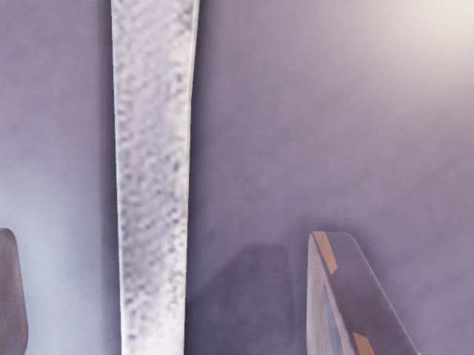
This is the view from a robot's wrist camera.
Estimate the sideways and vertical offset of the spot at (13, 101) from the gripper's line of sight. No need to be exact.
Left: 3 cm, then up: 3 cm
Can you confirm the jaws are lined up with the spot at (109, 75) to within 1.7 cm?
No
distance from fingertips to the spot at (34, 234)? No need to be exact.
3 cm
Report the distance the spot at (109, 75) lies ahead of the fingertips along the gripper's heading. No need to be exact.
2 cm
